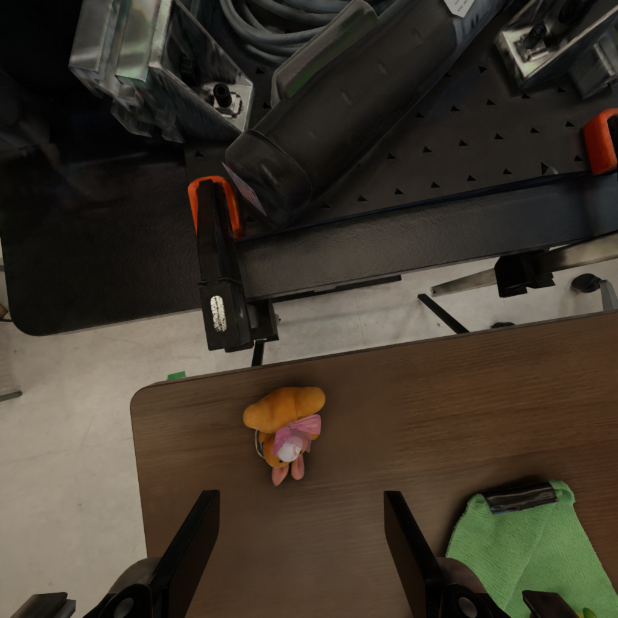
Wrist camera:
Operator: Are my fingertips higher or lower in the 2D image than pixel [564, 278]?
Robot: lower
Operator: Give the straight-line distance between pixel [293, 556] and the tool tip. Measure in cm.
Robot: 13.1
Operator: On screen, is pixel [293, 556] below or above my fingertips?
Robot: below
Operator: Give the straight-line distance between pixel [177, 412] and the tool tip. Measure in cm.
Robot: 13.1
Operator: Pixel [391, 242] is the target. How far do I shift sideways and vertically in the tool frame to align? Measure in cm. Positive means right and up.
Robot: 6.4, 14.5
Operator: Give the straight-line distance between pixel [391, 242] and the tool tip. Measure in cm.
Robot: 16.3
